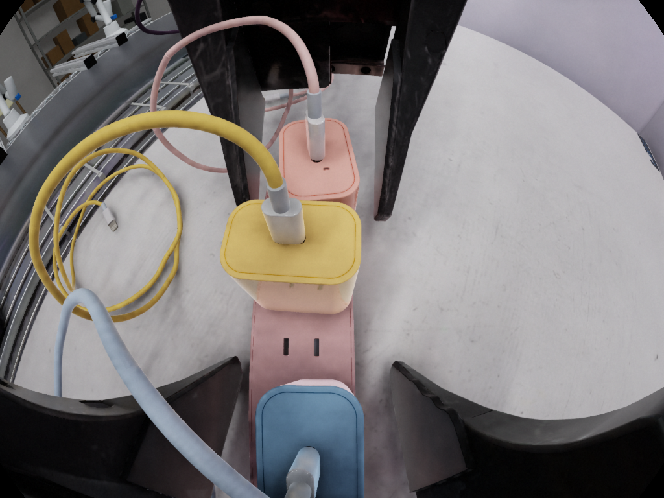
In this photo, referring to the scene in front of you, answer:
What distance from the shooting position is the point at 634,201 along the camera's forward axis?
18.6 cm

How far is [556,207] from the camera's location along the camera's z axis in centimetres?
17.3

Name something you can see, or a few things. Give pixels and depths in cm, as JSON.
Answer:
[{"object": "blue charging cable", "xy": [210, 459], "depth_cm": 2.3}, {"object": "yellow charging cable", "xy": [195, 123], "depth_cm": 4.1}, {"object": "yellow plug", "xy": [274, 274], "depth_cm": 7.6}, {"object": "pink charging cable", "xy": [227, 24], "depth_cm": 6.7}]

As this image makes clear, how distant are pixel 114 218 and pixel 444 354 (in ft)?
0.803

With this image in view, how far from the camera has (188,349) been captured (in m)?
0.130

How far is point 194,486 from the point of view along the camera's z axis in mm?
59

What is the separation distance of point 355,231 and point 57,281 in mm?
202

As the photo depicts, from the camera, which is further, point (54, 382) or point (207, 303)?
point (207, 303)

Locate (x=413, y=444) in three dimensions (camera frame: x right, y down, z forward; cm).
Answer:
(2.9, 7.1, 7.8)

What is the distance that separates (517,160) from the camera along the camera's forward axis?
194mm

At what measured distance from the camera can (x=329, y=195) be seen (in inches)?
3.44

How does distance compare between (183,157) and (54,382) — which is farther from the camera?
(183,157)

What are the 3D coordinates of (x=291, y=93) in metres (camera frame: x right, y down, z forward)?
(-0.028, -0.107, 0.165)

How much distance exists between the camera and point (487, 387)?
0.120m

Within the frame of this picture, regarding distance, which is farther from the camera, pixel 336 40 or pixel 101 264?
pixel 101 264

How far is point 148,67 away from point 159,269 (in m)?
0.382

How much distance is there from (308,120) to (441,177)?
0.134 meters

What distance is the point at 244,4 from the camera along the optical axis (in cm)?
8.9
